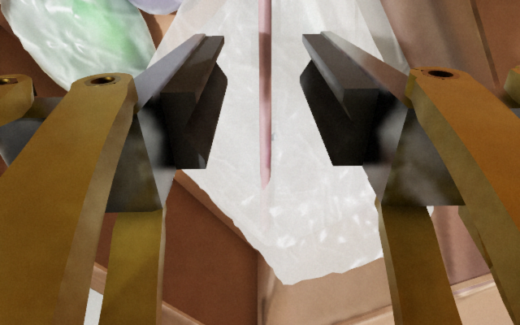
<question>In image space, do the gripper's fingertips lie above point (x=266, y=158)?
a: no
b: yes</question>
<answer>b: yes</answer>
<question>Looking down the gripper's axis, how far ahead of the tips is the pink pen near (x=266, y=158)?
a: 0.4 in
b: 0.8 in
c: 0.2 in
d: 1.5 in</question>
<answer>d: 1.5 in</answer>
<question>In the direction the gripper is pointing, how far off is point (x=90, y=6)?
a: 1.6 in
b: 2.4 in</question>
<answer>a: 1.6 in</answer>
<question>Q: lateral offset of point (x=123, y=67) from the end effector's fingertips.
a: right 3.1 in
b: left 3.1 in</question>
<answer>b: left 3.1 in</answer>
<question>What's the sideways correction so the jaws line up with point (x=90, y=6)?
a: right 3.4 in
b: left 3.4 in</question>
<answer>b: left 3.4 in</answer>
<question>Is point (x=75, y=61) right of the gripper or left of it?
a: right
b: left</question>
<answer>b: left</answer>
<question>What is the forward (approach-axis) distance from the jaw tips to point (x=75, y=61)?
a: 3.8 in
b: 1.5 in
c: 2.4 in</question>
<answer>b: 1.5 in</answer>
